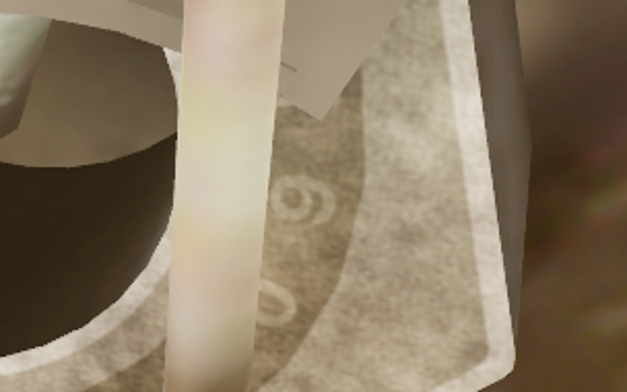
camera depth of the green handled screwdriver at pixel (223, 71) (cm) = 5.8
the spot at pixel (463, 296) range from camera (cm) = 15.8
the spot at pixel (368, 322) distance from lens (cm) = 16.2
camera distance difference the spot at pixel (23, 246) vs the spot at pixel (100, 316) (cm) = 2.8
the spot at pixel (458, 5) camera distance (cm) = 14.0
the spot at pixel (100, 316) to the green handled screwdriver at pixel (223, 71) straight line (cm) = 11.3
depth to the spot at pixel (196, 337) (cm) = 6.6
the spot at pixel (213, 161) depth from viewpoint (cm) = 6.0
